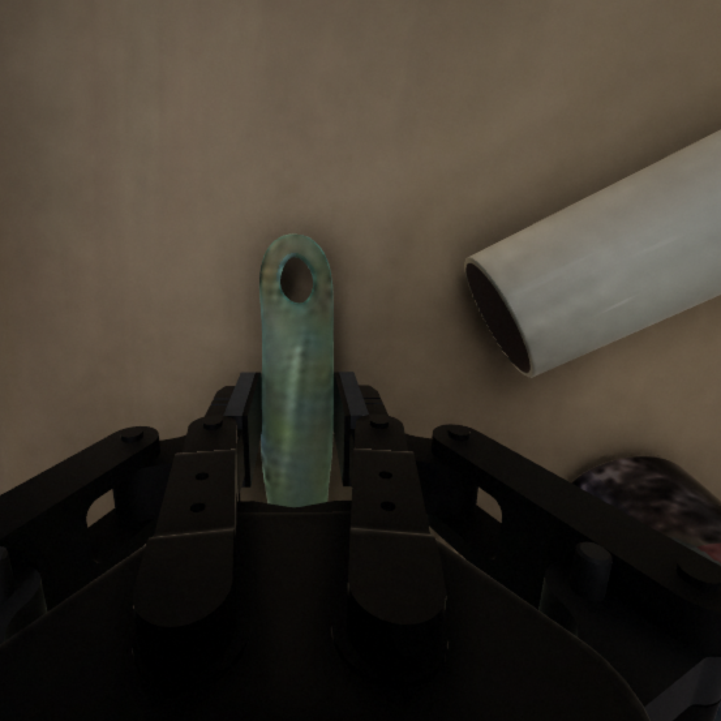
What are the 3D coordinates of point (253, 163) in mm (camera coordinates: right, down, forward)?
(-38, -69, 148)

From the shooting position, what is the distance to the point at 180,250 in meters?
0.156

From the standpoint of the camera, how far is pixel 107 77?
0.440 ft

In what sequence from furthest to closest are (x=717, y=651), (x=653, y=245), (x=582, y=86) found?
(x=582, y=86) > (x=653, y=245) > (x=717, y=651)

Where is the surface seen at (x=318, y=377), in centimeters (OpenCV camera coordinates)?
(-1.5, 0.5, 15.0)

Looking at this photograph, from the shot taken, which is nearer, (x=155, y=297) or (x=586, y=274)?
(x=586, y=274)

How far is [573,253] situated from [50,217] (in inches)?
6.88

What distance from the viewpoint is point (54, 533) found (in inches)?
3.05

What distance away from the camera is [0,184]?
0.467 ft

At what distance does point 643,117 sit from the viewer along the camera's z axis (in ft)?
0.507

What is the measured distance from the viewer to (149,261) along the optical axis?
15.7 centimetres

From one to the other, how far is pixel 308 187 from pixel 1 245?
0.118 metres

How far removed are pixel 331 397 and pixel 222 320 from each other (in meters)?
0.053

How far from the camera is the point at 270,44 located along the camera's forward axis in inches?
5.35

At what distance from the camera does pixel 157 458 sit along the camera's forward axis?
0.335ft

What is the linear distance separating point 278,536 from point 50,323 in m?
0.146

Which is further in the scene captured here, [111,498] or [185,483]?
[111,498]
